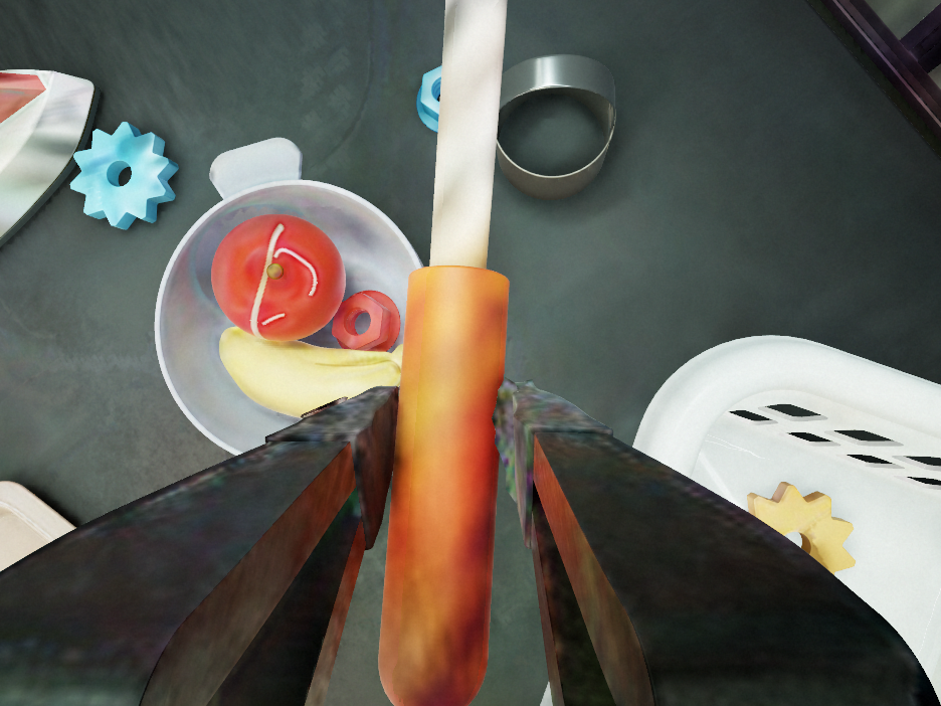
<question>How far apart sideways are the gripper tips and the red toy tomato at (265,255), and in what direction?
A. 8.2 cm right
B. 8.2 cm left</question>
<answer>B. 8.2 cm left</answer>
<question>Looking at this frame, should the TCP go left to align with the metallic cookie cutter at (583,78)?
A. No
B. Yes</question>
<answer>A. No</answer>
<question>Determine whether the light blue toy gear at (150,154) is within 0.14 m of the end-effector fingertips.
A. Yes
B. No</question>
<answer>B. No</answer>
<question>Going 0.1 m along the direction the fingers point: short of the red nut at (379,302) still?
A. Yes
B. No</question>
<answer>A. Yes</answer>
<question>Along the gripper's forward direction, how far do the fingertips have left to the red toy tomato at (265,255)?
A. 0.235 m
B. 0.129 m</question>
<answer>B. 0.129 m</answer>
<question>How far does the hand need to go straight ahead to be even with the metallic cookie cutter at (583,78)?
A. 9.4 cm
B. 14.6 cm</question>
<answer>B. 14.6 cm</answer>
